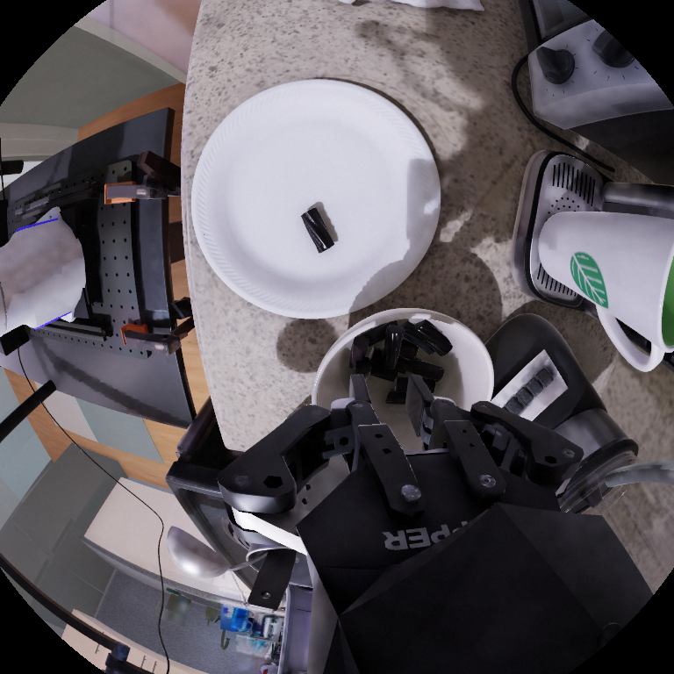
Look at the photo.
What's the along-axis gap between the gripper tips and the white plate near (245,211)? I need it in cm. 10.5 cm
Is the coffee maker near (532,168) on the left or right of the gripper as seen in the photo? Right
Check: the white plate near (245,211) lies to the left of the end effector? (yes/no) Yes
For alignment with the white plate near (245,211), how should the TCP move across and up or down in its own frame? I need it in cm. Left: 11.1 cm, up: 12.6 cm
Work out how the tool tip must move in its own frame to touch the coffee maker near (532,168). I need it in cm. Right: 16.4 cm, up: 18.4 cm, forward: 7.0 cm
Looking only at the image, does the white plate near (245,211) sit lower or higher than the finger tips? Higher
